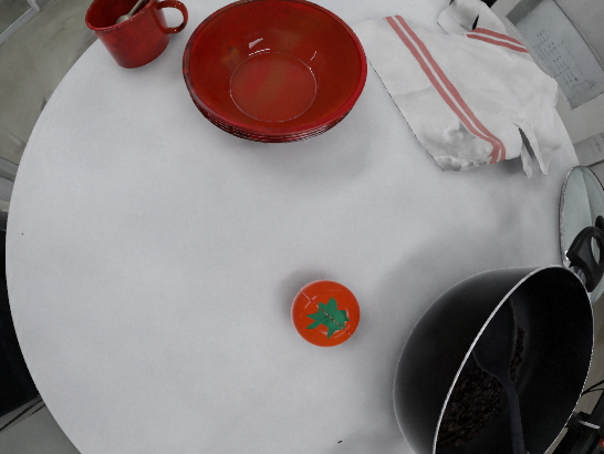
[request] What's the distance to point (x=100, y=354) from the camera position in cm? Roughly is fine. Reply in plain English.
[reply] From the viewpoint of this photo, point (x=100, y=354) is 23 centimeters away.
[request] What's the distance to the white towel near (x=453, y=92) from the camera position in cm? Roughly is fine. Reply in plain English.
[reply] From the viewpoint of this photo, the white towel near (x=453, y=92) is 30 centimeters away.
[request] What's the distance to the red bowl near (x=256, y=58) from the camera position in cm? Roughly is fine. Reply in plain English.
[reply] From the viewpoint of this photo, the red bowl near (x=256, y=58) is 26 centimeters away.
